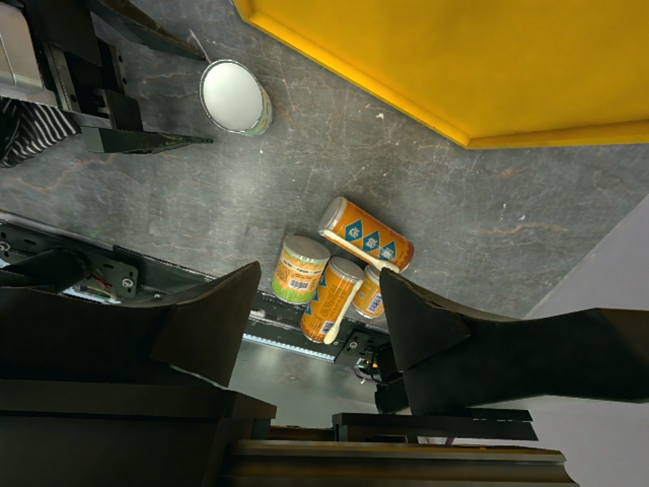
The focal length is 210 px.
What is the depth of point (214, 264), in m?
0.378
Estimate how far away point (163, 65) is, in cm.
26.2
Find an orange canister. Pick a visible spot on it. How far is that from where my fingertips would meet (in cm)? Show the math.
Where the fingertips would meet: at (320, 265), depth: about 14.3 cm
Orange canister: at (391, 249), depth: about 31.3 cm
Ahead = object depth - fingertip depth = 31.3 - 14.3 = 17.0 cm
Right of the fingertips: about 10.5 cm
Down from the fingertips: about -0.6 cm
Straight-line distance = sqrt(ahead^2 + right^2 + down^2) = sqrt(17.0^2 + 10.5^2 + (-0.6)^2) = 20.0 cm
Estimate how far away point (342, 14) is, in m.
0.182
